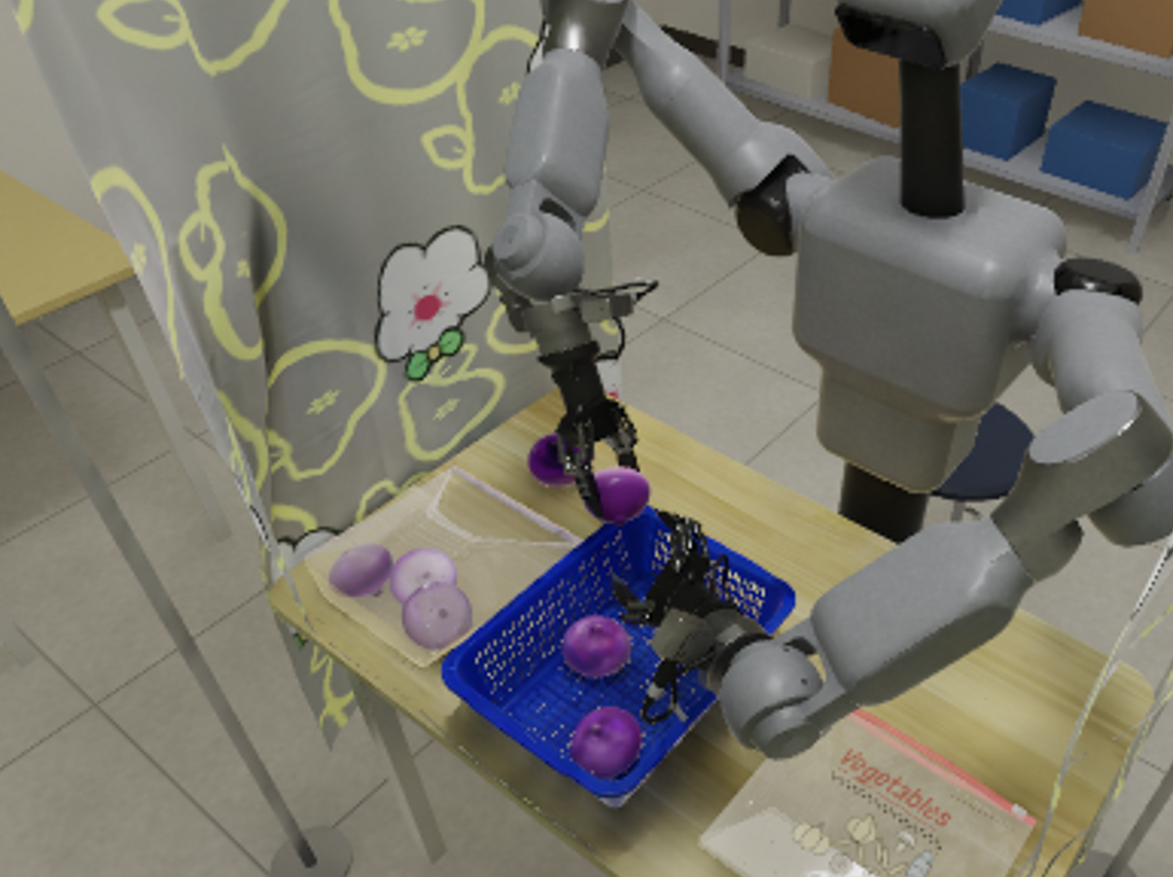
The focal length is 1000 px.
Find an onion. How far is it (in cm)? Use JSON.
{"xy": [595, 634], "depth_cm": 116.9}
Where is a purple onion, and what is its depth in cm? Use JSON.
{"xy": [620, 494], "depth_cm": 113.2}
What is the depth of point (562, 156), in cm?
109.4
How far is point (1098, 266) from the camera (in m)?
1.095
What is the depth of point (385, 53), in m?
1.125
